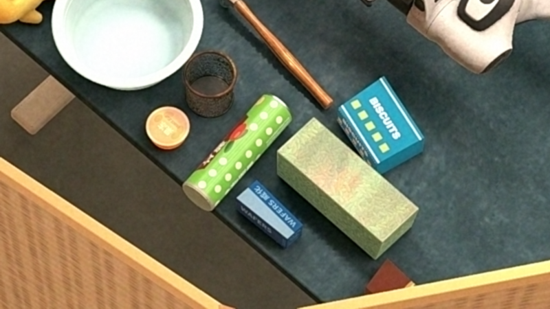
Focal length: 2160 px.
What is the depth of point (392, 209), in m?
3.750
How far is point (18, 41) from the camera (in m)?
3.961
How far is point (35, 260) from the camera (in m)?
2.983
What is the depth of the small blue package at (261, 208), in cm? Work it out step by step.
Actual size ≈ 12.5 cm
Edges: (243, 191), (294, 241)
Size in the image = √((294 − 243)² + (241 − 191)²) = 71 px
Distance from the camera = focal length × actual size ÷ size in the image = 2160 × 12.5 ÷ 71 = 380.3 cm
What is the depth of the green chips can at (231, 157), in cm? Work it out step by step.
Actual size ≈ 22.0 cm
Edges: (203, 190), (282, 102)
Size in the image = √((282 − 203)² + (190 − 102)²) = 118 px
Distance from the camera = focal length × actual size ÷ size in the image = 2160 × 22.0 ÷ 118 = 402.7 cm
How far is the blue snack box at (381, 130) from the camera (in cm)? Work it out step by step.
Actual size ≈ 14.6 cm
Edges: (357, 94), (402, 161)
Size in the image = √((402 − 357)² + (161 − 94)²) = 81 px
Distance from the camera = focal length × actual size ÷ size in the image = 2160 × 14.6 ÷ 81 = 389.3 cm
